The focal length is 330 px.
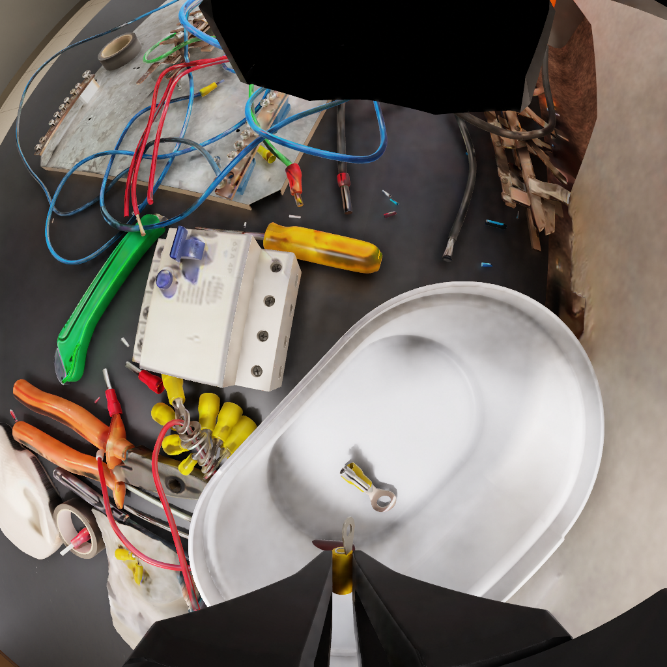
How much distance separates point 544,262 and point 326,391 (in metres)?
0.20

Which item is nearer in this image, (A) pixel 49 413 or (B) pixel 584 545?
(B) pixel 584 545

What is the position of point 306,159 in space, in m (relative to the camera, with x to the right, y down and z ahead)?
(-0.021, -0.134, 0.233)

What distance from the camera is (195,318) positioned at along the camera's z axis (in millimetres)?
150

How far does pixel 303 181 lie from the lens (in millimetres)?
231

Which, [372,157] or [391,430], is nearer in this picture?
[372,157]

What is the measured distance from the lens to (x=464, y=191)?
22.6 centimetres

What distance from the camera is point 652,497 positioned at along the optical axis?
7.6 cm

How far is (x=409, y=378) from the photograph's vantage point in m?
0.22

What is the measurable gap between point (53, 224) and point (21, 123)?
249 mm

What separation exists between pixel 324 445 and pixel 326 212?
0.16m

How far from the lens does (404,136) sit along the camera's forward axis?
235mm

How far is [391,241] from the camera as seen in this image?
0.741 ft

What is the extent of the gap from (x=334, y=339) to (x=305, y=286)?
0.04m

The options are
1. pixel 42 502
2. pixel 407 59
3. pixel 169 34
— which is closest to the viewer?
pixel 407 59

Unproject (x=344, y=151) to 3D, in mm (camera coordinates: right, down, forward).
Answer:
(9, -137, 225)

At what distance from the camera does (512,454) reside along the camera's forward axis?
16.1 cm

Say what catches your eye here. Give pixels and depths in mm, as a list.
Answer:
- red wire (212, 60): 210 mm
- dark grey tape roll (122, 51): 219 mm
- comb busbar (539, 206): 192 mm
- orange pliers (117, 443): 193 mm
- white circuit breaker (219, 331): 149 mm
